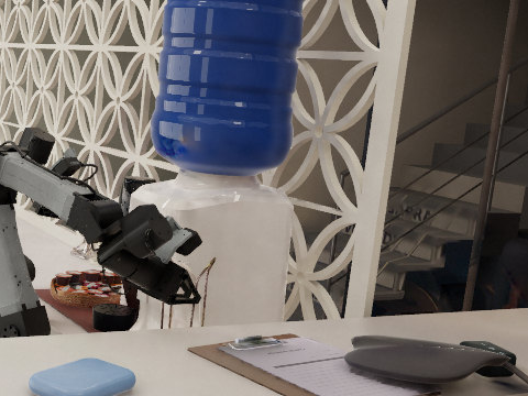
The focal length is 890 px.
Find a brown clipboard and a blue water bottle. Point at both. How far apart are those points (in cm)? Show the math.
Brown clipboard: pixel (350, 387), depth ~ 130.9 cm
Blue water bottle: pixel (253, 84), depth ~ 167.9 cm
Difference in the image plane ~ 52.1 cm
Depth difference = 167.9 - 130.9 = 37.0 cm
Distance = sqrt(difference in the image plane**2 + depth difference**2) = sqrt(52.1**2 + 37.0**2) = 63.9 cm
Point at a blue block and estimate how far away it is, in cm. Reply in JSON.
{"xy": [65, 381], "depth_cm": 117.2}
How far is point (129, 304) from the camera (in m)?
2.173
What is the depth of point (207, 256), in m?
1.721
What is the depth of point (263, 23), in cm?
166.1
